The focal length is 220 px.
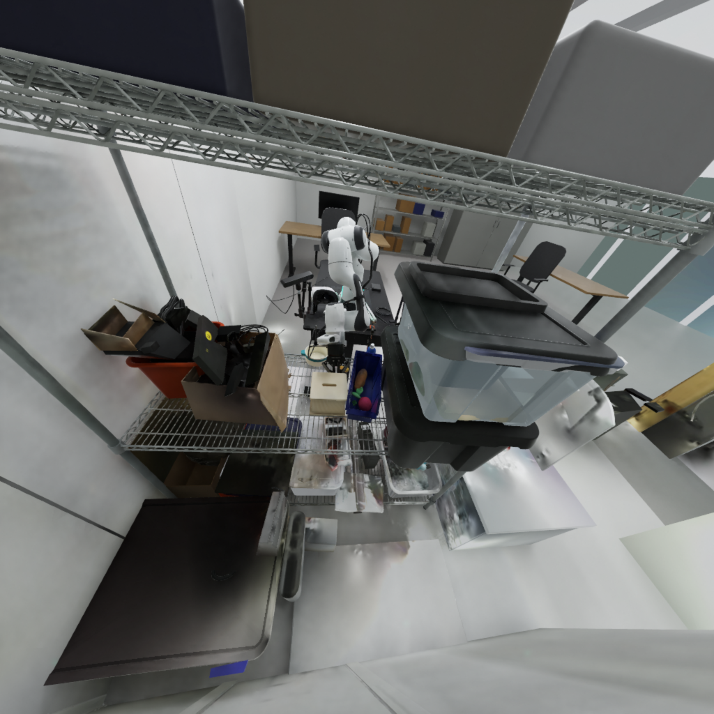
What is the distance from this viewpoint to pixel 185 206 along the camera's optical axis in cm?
110.5

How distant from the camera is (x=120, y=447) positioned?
29.42 inches

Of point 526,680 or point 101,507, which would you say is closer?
point 526,680

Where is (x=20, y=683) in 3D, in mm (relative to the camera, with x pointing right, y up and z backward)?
(-833, -808, -554)

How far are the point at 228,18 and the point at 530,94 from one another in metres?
0.404

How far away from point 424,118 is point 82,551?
4.513 feet

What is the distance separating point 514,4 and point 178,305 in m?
1.201

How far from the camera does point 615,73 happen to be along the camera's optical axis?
30.8cm

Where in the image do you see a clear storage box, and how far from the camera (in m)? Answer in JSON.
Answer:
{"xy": [434, 384], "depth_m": 0.572}

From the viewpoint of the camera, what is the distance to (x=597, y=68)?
30.5 centimetres

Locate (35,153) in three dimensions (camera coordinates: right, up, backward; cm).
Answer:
(-76.6, 48.5, -53.4)

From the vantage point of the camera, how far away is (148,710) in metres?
0.645

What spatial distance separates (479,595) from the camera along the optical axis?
44.57 inches

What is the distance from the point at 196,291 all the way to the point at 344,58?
4.268ft

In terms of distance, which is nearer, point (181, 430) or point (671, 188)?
point (671, 188)

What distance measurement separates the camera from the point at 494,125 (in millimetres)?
321

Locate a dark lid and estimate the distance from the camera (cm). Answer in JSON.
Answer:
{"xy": [463, 321], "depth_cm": 51.0}

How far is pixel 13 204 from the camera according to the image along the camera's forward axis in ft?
1.640

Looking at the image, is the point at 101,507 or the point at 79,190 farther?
the point at 101,507
